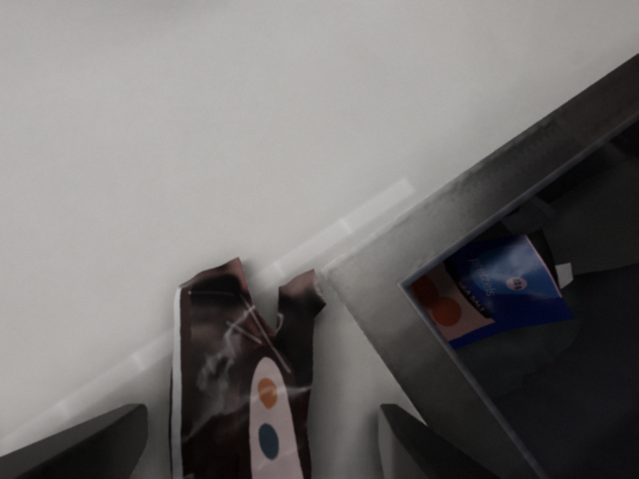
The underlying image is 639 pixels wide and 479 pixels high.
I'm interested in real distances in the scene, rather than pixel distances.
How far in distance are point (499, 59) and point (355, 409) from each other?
0.123 meters

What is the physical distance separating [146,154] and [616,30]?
0.554 ft

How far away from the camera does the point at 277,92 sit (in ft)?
0.344

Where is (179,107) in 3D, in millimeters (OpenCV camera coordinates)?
(-47, -44, 103)

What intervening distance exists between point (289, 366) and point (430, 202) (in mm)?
62

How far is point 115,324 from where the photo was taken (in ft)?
0.287

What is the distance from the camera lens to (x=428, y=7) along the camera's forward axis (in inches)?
4.46

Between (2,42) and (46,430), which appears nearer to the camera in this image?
(46,430)

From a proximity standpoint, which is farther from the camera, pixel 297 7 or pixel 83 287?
pixel 297 7

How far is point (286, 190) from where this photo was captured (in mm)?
97

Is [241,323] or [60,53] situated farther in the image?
[60,53]

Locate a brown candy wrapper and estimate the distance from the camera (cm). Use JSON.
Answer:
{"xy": [240, 437], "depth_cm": 6.7}

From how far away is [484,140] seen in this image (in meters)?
0.101

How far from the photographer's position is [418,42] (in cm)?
11.0

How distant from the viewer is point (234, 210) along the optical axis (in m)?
0.095

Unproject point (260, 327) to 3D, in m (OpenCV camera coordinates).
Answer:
(-0.015, 0.022, 0.078)

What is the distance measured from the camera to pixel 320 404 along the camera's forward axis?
0.083 meters

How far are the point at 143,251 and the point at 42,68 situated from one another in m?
0.077
